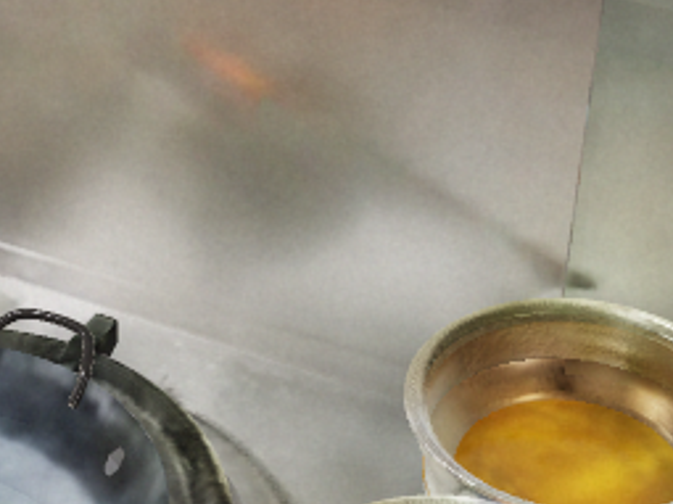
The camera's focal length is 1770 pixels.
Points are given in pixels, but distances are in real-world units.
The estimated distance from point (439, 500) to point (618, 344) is 0.28 m.
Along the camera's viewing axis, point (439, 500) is 1.31 m out.
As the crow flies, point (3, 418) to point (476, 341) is 0.40 m.
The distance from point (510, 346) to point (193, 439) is 0.28 m.
